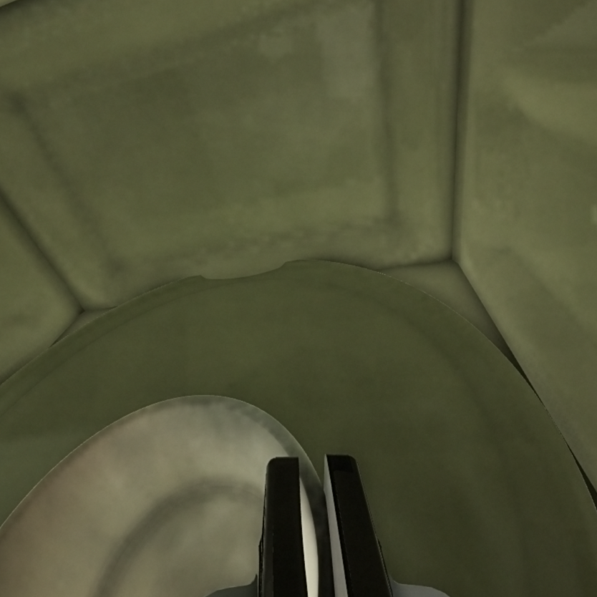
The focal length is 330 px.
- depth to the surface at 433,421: 13.7cm
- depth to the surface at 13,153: 22.1cm
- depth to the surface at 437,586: 9.8cm
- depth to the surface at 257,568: 10.2cm
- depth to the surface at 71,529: 10.1cm
